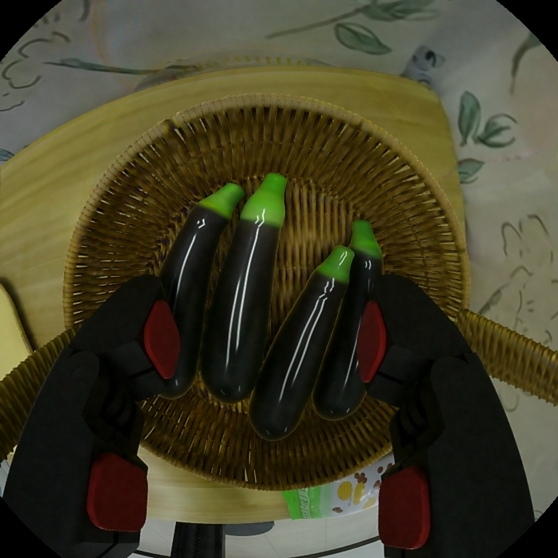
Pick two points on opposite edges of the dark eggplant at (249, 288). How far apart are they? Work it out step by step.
Real size ≈ 3.6 cm
Edges: (216, 281), (272, 293)
Size in the image = √((272 − 216)² + (293 − 281)²) = 57 px
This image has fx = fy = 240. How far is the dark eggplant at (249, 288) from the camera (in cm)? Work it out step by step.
Depth = focal length × real size ÷ size in the image = 240 × 3.6 ÷ 57 = 15.2 cm
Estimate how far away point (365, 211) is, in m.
0.173
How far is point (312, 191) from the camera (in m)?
0.172
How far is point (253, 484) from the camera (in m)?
0.136
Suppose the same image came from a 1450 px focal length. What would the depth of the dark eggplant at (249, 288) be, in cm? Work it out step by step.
Depth = focal length × real size ÷ size in the image = 1450 × 3.6 ÷ 57 = 91.6 cm
